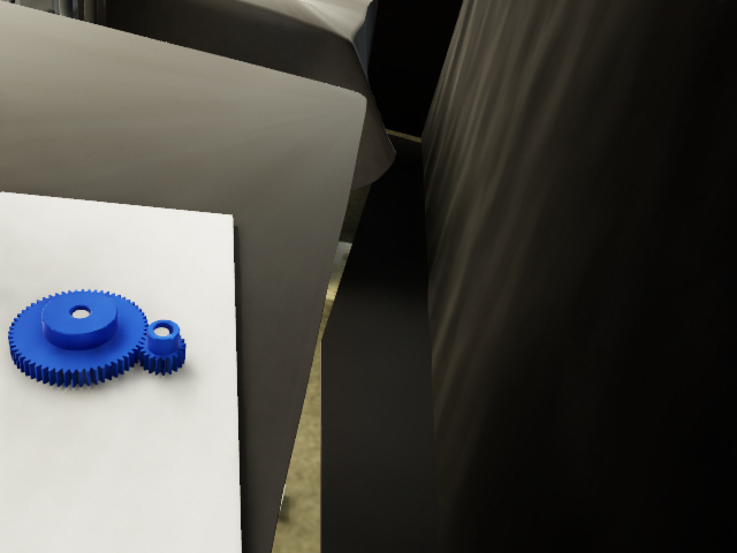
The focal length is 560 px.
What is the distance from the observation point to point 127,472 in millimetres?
236

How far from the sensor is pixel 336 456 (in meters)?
1.287

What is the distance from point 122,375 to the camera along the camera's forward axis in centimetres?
27.7

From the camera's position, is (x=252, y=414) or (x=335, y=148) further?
(x=335, y=148)

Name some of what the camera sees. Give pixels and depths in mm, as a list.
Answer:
- flat black panel (366, 319): 1720 mm

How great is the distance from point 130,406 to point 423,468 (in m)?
1.148

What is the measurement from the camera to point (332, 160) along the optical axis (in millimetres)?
563

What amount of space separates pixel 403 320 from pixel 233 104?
1210mm

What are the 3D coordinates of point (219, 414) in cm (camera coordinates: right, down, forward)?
(-7.2, 6.6, 27.1)

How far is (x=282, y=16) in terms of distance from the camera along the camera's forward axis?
1.282 metres

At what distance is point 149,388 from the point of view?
27.4 centimetres

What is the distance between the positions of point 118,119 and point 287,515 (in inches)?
35.34

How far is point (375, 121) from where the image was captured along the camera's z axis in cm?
141.2

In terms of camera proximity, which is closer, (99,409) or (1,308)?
(99,409)

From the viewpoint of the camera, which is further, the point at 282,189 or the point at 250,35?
the point at 250,35

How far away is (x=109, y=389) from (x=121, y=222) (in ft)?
0.492

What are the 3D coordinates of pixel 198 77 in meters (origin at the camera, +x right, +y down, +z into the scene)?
(-0.201, -0.235, 0.667)

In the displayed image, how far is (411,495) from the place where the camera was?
4.098ft
